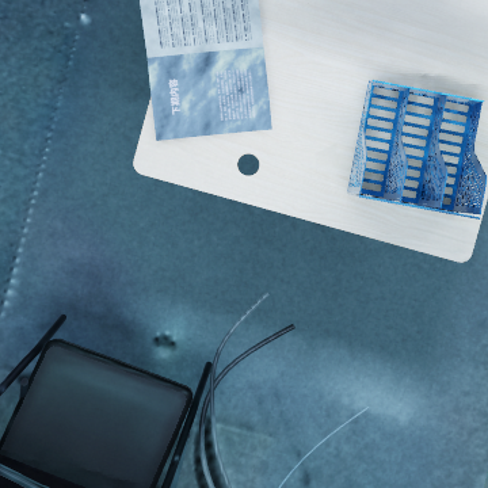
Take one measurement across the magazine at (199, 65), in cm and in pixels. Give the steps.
True span ≈ 25.9 cm
Endpoints: (149, 71), (265, 58)
Span in the image = √((265 - 149)² + (71 - 58)²) = 117 px
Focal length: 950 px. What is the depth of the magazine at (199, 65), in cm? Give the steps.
Depth = focal length · true span / span in the image = 950 · 25.9 / 117 = 210.3 cm
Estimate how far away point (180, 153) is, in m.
2.133
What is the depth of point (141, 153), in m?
2.124
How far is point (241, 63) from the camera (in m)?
2.127
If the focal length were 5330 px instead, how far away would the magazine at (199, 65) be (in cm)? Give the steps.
Depth = focal length · true span / span in the image = 5330 · 25.9 / 117 = 1179.9 cm
